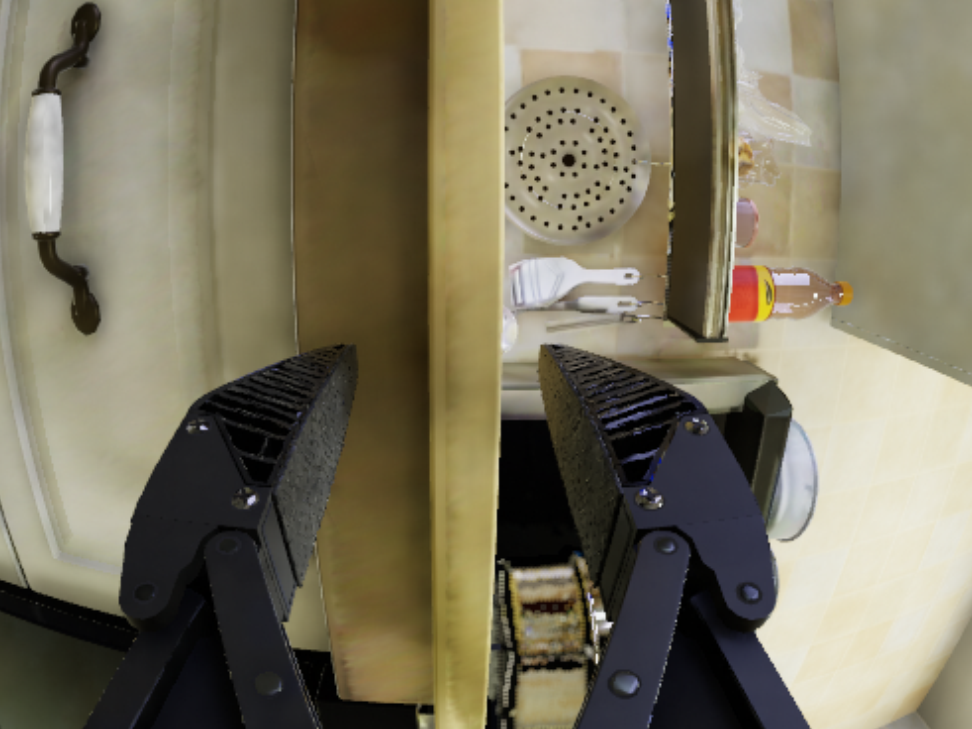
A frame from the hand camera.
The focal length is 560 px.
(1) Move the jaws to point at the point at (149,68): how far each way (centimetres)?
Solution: 12.7 centimetres to the left and 8.6 centimetres up
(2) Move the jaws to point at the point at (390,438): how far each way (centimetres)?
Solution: 2.1 centimetres to the left and 4.8 centimetres down
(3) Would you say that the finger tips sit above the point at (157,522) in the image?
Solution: yes
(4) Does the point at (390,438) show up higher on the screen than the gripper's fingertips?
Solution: no
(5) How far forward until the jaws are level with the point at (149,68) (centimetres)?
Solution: 8.4 centimetres
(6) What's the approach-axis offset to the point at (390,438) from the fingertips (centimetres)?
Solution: 2.1 centimetres
